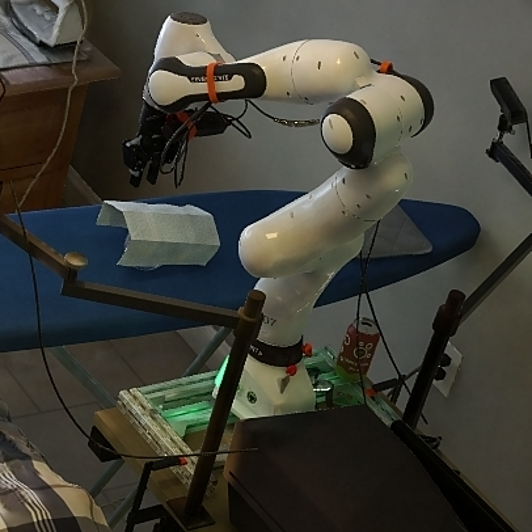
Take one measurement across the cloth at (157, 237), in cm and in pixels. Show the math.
Physical span ≈ 12.2 cm
Edges: (157, 204), (157, 266)
Span in the image = 266 - 204 = 62 px
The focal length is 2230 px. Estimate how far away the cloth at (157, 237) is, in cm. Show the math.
Distance = focal length · physical span / span in the image = 2230 · 12.2 / 62 = 438.8 cm
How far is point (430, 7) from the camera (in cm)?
477.1
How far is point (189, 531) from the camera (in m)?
3.931
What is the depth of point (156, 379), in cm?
561.5
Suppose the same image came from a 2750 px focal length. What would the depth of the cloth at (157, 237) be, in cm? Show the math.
Distance = focal length · physical span / span in the image = 2750 · 12.2 / 62 = 541.1 cm
